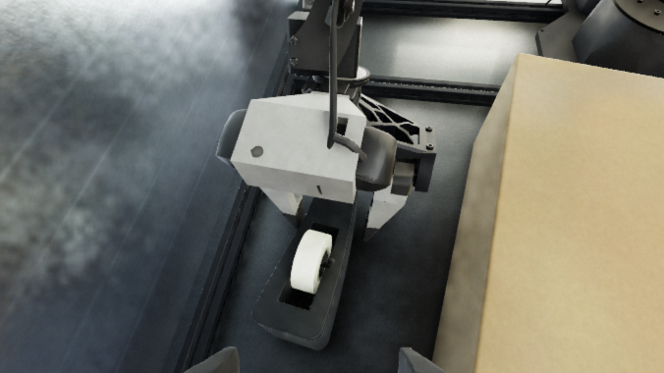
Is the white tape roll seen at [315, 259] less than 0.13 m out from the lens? No.
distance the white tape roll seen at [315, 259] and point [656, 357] About 0.202 m.
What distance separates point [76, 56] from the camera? 0.183 m from the camera.
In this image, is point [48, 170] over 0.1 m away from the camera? Yes.
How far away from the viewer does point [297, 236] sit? That's 0.303 m.
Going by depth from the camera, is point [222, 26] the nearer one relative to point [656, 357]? No.
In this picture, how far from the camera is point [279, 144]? It's about 0.151 m away.
